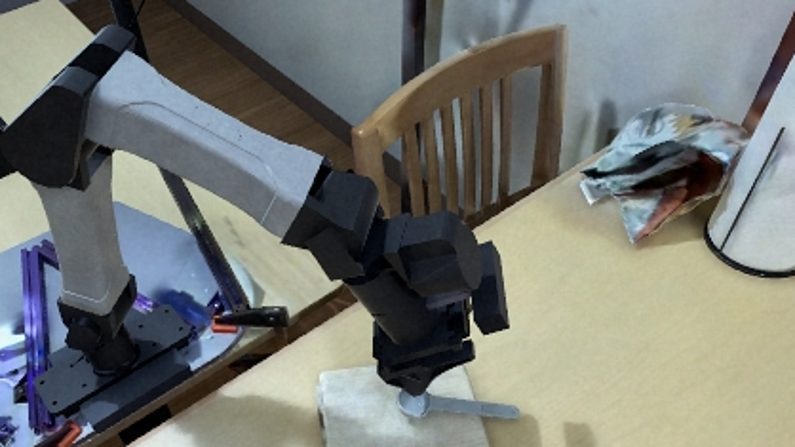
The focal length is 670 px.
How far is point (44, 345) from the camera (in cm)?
91.4
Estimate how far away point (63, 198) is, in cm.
61.2
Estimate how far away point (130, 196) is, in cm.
115.7
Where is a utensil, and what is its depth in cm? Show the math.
Position in the image: (423, 404)
Opposite edges: (397, 403), (520, 413)
Apparent span = √((520 − 397)² + (413 − 403)²) = 123 px
True span ≈ 14.7 cm
Distance from the camera = focal length × true span / apparent span = 670 × 14.7 / 123 = 80.1 cm
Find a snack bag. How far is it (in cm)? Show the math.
Position in the image: (655, 164)
Opposite edges: (625, 125), (703, 201)
Apparent span = √((703 − 625)² + (201 − 125)²) = 109 px
True span ≈ 16.8 cm
Distance from the camera = focal length × true span / apparent span = 670 × 16.8 / 109 = 103.3 cm
